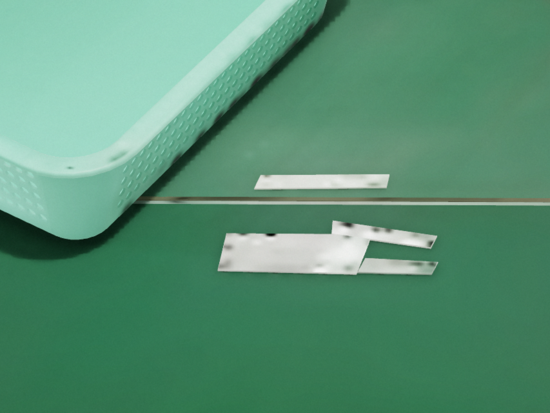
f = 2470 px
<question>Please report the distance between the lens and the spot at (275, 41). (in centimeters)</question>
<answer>188</answer>
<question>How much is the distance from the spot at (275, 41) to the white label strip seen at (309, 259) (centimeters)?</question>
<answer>21</answer>
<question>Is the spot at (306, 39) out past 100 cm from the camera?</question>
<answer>Yes.</answer>
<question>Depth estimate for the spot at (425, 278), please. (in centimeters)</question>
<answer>175</answer>
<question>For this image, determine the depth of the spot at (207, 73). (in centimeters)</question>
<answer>176</answer>
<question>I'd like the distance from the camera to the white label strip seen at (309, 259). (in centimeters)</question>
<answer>176</answer>
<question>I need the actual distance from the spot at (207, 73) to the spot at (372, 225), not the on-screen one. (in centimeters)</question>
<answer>16</answer>
